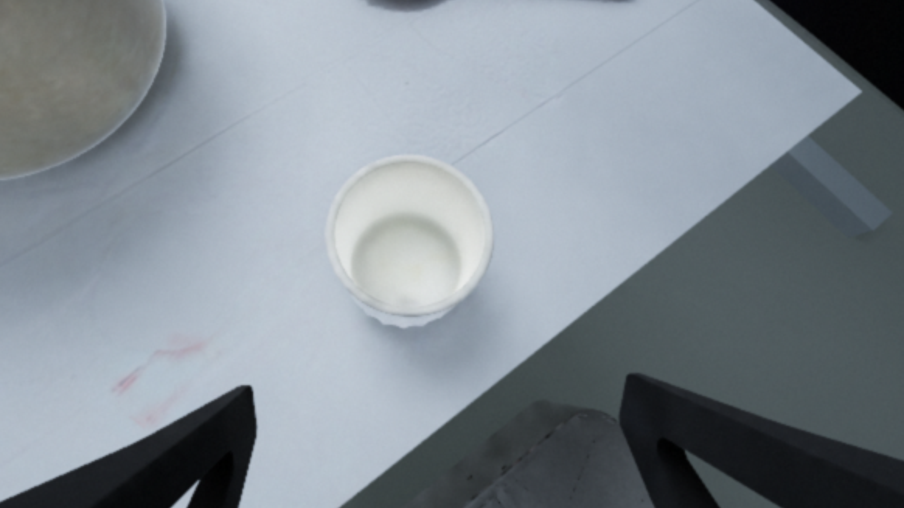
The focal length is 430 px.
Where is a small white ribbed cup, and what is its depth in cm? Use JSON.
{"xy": [443, 238], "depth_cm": 22.5}
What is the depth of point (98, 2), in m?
0.187
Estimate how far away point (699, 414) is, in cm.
7.8
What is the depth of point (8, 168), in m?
0.208
